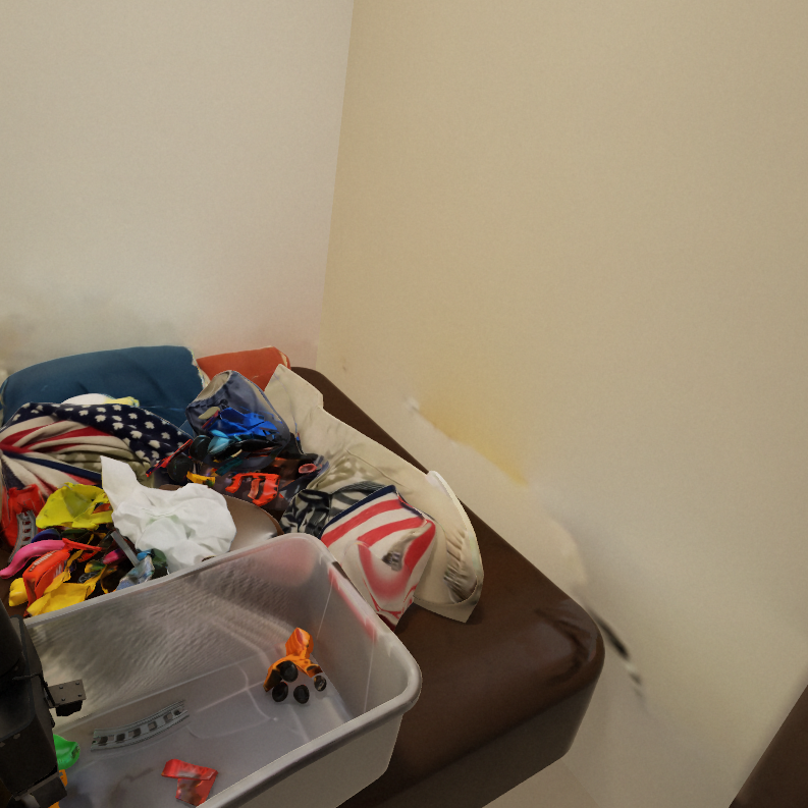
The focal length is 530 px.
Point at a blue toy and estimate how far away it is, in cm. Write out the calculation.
Pixel: (255, 430)
Endpoints: (199, 416), (274, 433)
Apparent size = √((274 - 199)² + (433 - 416)²) = 77 px
Real size ≈ 15.5 cm
Depth = focal length × real size / apparent size = 530 × 15.5 / 77 = 106.7 cm
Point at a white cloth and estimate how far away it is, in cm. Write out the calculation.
Pixel: (176, 529)
Endpoints: (112, 508), (232, 542)
Apparent size = √((232 - 112)² + (542 - 508)²) = 125 px
Real size ≈ 20.2 cm
Depth = focal length × real size / apparent size = 530 × 20.2 / 125 = 85.6 cm
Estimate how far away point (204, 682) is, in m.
0.741
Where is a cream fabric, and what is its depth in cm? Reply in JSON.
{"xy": [336, 443], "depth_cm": 106.5}
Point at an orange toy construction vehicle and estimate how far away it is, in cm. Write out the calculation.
Pixel: (300, 641)
Endpoints: (263, 682), (312, 647)
Apparent size = √((312 - 263)² + (682 - 647)²) = 60 px
Real size ≈ 8.5 cm
Depth = focal length × real size / apparent size = 530 × 8.5 / 60 = 75.1 cm
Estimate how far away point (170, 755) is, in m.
0.651
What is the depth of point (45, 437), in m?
1.067
